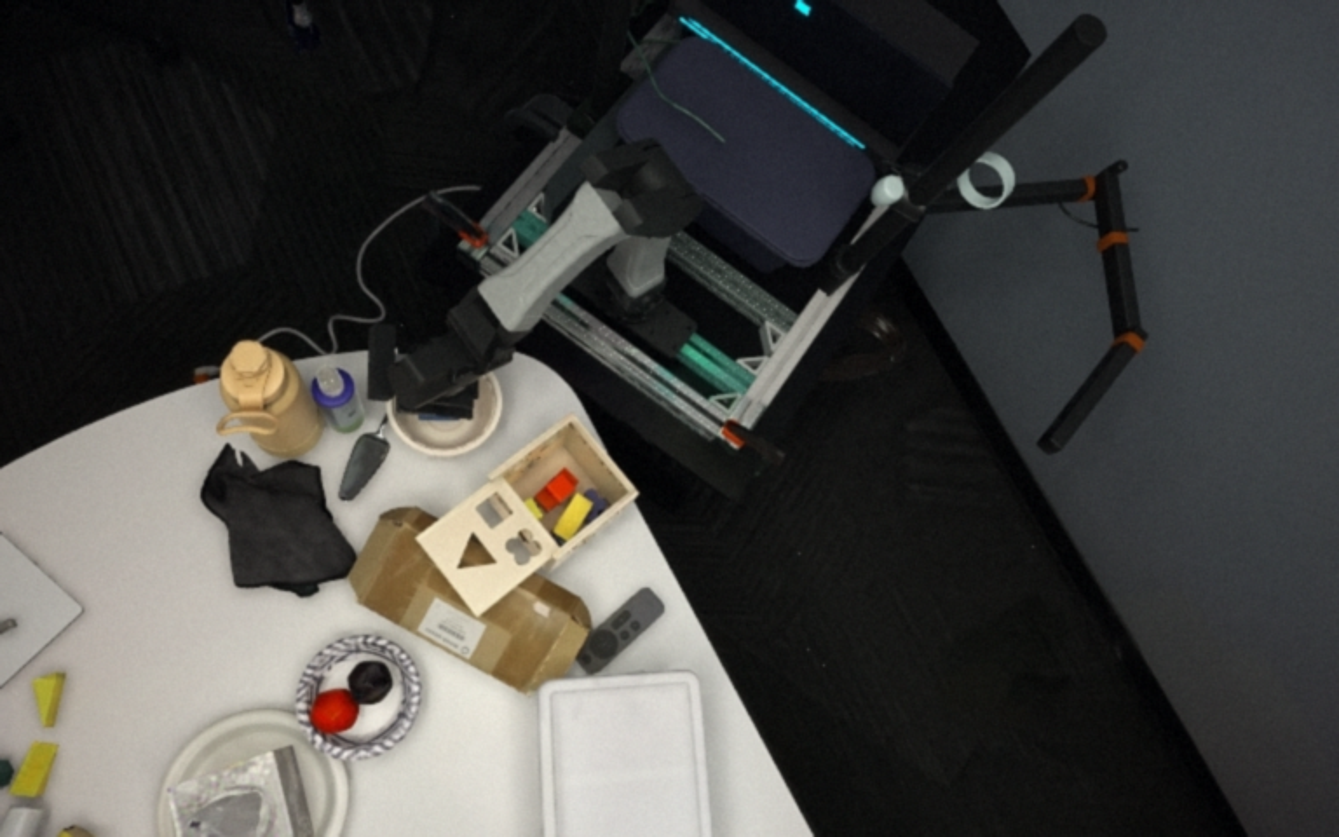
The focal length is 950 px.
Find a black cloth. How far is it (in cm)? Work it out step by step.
Location: (290, 508)
Opposite edges: (248, 457), (306, 596)
Span in pixels = √((306 - 248)² + (596 - 457)²) = 151 px
Actual span ≈ 20.8 cm
Depth = focal length · actual span / span in pixels = 950 · 20.8 / 151 = 130.9 cm
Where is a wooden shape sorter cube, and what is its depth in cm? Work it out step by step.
Location: (448, 544)
Opposite edges: (448, 581), (606, 452)
Span in pixels = √((606 - 448)² + (581 - 452)²) = 204 px
Actual span ≈ 25.6 cm
Depth = focal length · actual span / span in pixels = 950 · 25.6 / 204 = 119.2 cm
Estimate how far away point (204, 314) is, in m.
2.056
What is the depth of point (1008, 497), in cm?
231.7
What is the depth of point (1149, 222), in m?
1.655
